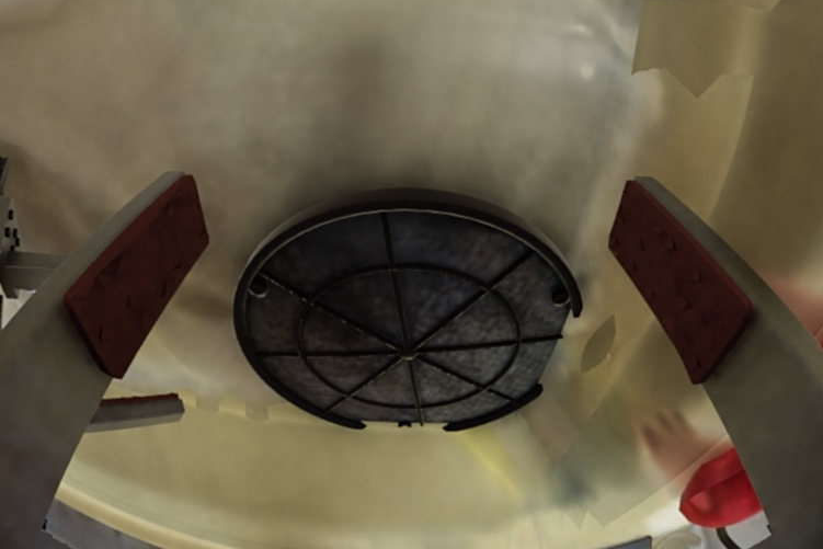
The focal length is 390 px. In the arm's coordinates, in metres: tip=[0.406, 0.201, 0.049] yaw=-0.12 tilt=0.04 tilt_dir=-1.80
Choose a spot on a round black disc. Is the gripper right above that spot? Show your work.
Round black disc: at (490, 324)
Where the gripper would land: (411, 113)
Error right in the picture ≈ 0.038 m
Error up in the picture ≈ -0.094 m
Picture right, in the arm's axes = (cos(yaw), sin(yaw)) = (cos(-0.12), sin(-0.12)) = (0.993, -0.120)
Picture up, in the arm's axes = (-sin(yaw), cos(yaw)) = (0.120, 0.993)
Move = error right · picture right + error up · picture up = 0.038 · (0.993, -0.120) + (-0.094) · (0.120, 0.993) = (0.026, -0.098) m
Target = tip + move = (0.406, 0.201) + (0.026, -0.098) = (0.432, 0.103) m
Distance to move = √(0.026² + (-0.098)²) = 0.101 m
Lined up (within 0.02 m)? 0.101 ≥ 0.02, so no
